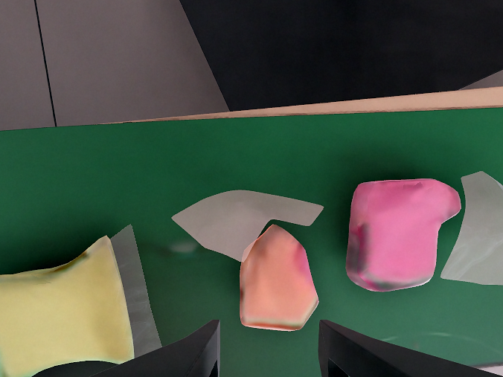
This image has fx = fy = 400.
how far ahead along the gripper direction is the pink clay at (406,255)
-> 2.5cm.
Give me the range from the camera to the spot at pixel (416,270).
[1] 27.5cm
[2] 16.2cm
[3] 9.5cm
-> [2] 16.2cm
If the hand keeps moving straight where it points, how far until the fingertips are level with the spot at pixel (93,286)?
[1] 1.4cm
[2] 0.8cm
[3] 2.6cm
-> [3] 2.6cm
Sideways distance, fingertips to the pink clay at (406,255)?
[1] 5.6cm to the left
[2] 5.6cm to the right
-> [2] 5.6cm to the right
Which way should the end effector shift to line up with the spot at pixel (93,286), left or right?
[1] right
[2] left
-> [2] left
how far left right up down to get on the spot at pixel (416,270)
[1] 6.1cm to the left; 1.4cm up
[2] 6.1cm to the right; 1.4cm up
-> [2] 6.1cm to the right; 1.4cm up
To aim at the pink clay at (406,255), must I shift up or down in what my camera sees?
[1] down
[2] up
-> [2] up
